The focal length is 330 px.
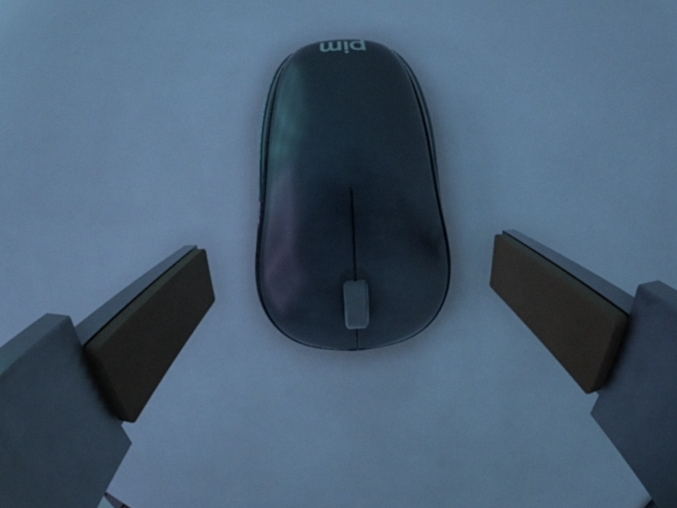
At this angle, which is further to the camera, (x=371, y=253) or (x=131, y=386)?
(x=371, y=253)

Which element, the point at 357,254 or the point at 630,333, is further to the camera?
the point at 357,254

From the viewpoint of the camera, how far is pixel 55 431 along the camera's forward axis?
2.8cm

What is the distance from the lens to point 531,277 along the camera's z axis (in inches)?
2.42

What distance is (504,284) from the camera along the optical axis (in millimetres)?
75

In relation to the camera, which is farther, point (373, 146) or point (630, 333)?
point (373, 146)

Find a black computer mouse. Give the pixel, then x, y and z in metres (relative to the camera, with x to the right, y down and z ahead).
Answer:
[322,205], at (-0.004, -0.012, 0.079)

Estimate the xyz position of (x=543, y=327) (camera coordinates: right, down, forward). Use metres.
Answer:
(0.041, 0.015, 0.057)

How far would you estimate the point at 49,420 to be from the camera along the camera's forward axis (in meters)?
0.027

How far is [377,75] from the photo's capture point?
7.9cm

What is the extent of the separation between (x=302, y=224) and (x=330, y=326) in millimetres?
31

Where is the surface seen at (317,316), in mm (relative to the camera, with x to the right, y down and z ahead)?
(-6, 18, 91)

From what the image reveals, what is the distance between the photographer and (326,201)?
0.260 ft

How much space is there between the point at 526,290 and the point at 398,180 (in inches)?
1.57

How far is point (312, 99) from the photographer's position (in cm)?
7.8

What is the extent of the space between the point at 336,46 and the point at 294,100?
22 mm

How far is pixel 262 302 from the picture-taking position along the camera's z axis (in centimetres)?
9.5

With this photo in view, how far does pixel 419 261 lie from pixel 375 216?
18mm
